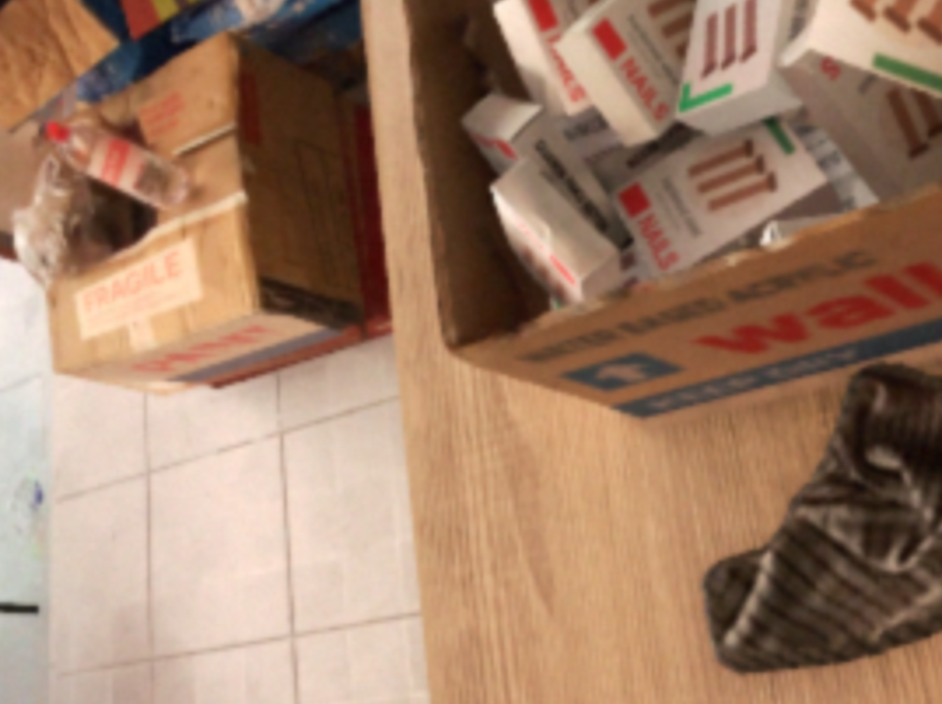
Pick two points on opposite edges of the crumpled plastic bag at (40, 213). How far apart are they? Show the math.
Actual span ≈ 19.0 cm
Edges: (37, 283), (44, 161)
Apparent span = √((44 - 37)² + (283 - 161)²) = 122 px
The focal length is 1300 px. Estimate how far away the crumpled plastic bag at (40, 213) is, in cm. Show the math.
Depth = focal length × actual span / apparent span = 1300 × 19.0 / 122 = 202.5 cm
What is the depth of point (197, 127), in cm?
185.4
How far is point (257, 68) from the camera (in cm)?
189.2
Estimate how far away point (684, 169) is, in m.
0.659
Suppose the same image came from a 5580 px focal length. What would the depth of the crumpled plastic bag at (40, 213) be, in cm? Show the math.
Depth = focal length × actual span / apparent span = 5580 × 19.0 / 122 = 869.0 cm
